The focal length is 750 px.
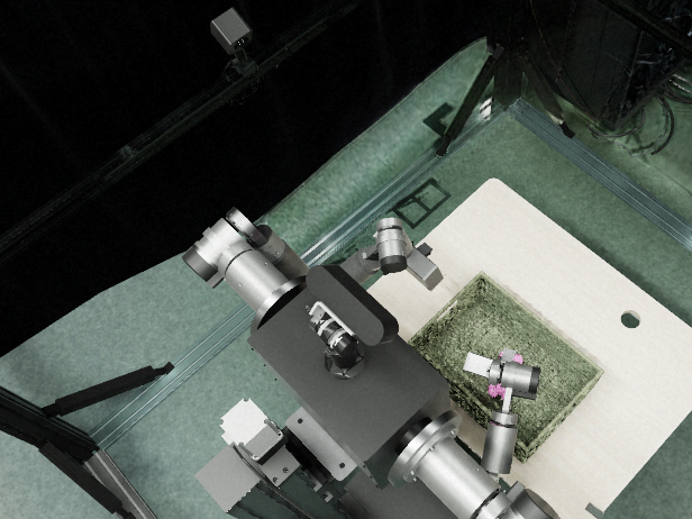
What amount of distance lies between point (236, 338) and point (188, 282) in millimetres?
300

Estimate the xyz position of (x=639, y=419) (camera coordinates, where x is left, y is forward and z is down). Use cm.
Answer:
(-69.1, 168.4, 37.8)

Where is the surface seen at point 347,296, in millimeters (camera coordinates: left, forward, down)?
(-3, 1059, 52)

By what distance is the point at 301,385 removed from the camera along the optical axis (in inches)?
46.87

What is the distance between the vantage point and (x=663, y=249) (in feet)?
8.321

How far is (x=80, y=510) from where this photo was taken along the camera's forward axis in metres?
2.453

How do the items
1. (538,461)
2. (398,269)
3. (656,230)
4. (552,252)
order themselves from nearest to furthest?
1. (398,269)
2. (538,461)
3. (552,252)
4. (656,230)

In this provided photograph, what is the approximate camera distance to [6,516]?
2.485 metres

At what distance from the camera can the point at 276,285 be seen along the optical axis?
4.390ft

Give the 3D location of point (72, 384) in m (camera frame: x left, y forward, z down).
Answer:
(0.924, 2.663, 0.430)

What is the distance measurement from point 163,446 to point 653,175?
1.971 meters

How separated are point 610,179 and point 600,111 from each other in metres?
0.248

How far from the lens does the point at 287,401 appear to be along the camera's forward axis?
2507mm

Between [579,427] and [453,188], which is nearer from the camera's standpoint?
[579,427]

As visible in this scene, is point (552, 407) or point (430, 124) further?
point (430, 124)

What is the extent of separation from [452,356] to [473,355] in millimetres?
226

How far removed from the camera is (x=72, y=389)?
8.711 ft

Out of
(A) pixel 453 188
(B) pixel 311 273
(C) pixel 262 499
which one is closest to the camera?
(B) pixel 311 273

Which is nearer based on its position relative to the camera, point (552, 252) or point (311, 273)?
point (311, 273)

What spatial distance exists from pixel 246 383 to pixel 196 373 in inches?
7.20

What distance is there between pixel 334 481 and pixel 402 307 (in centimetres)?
66.7

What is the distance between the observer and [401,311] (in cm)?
191.7

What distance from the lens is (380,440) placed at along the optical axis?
1.128 metres
